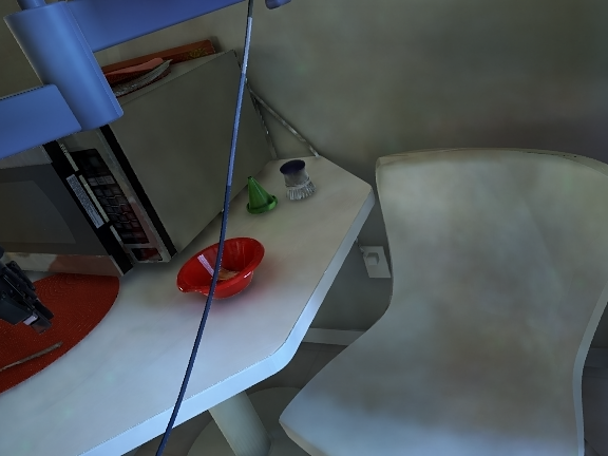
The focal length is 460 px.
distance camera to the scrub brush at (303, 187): 100.6 cm
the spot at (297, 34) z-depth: 105.1 cm
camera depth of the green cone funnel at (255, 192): 100.0 cm
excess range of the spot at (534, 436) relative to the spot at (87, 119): 46.9 cm
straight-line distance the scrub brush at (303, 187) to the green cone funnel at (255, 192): 10.3 cm
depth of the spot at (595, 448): 103.9 cm
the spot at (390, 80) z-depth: 102.0 cm
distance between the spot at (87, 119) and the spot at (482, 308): 84.1 cm
